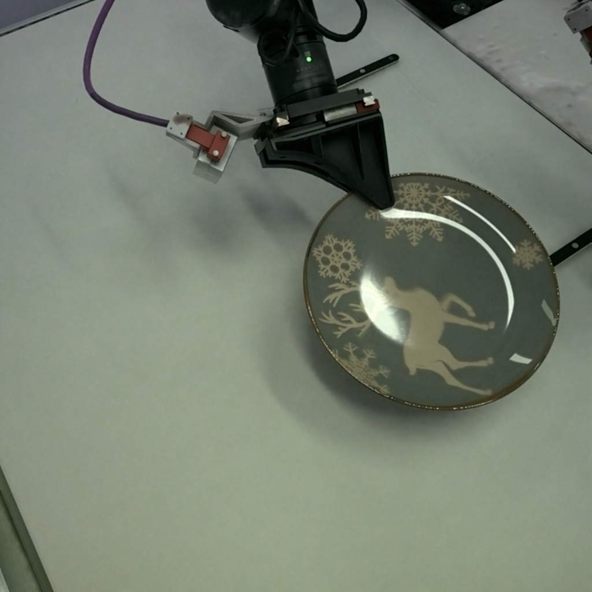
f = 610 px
1. Say how far the surface at (x=86, y=65) is from the grey plate at (x=407, y=324). In m, please. A rough figure will do. Digits only.
0.34
2. How far does the camera sit from the grey plate at (x=407, y=324)? In m, please. A rough figure will do. Digits only.
0.51
3. How far does the camera sit from the surface at (x=265, y=391)? In m, please. A rough figure will do. Digits only.
0.56
4. I want to know how far the surface at (x=202, y=245) is from the camera. In m, please. A rough figure will do. Digits only.
0.65
